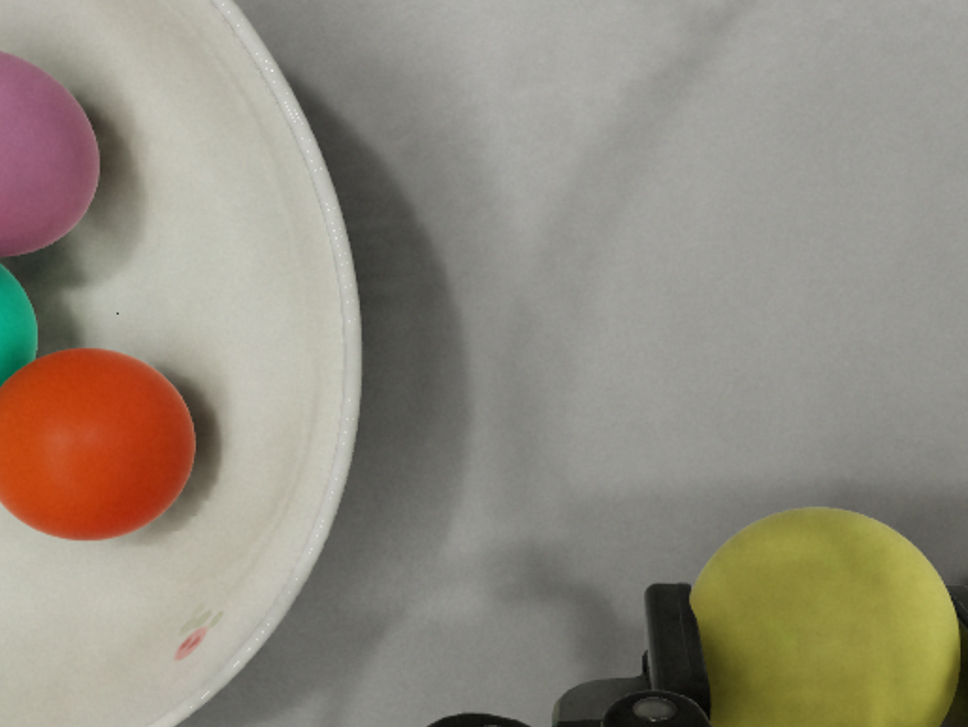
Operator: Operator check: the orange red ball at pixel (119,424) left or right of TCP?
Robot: Left.
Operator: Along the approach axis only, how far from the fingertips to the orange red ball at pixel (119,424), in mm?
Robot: About 52 mm.
